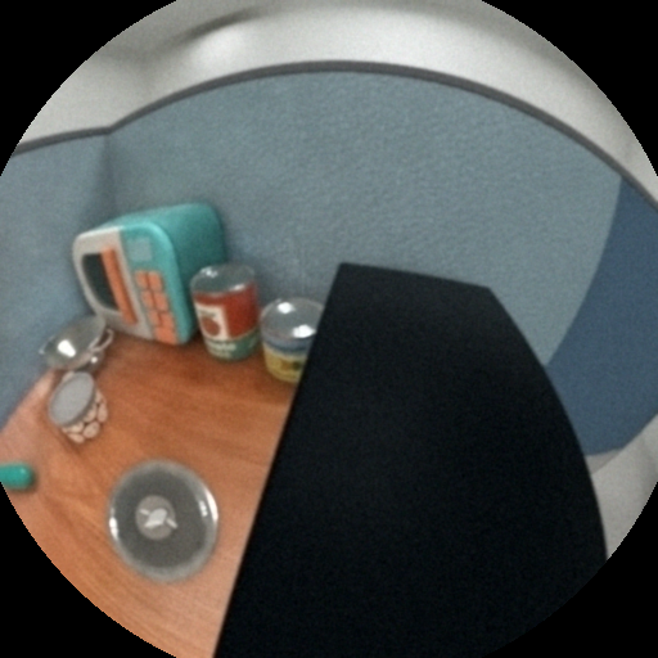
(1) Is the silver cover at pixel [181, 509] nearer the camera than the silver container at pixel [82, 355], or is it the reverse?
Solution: the silver cover
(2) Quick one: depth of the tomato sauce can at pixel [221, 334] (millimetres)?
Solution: about 229 mm
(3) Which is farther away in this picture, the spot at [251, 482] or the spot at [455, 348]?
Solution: the spot at [251, 482]
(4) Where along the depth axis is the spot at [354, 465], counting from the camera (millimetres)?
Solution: about 75 mm
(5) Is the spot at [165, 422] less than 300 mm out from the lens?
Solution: yep
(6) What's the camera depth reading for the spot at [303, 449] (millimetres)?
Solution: about 79 mm
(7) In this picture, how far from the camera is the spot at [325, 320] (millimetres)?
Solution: about 142 mm
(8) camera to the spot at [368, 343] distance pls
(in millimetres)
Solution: about 127 mm
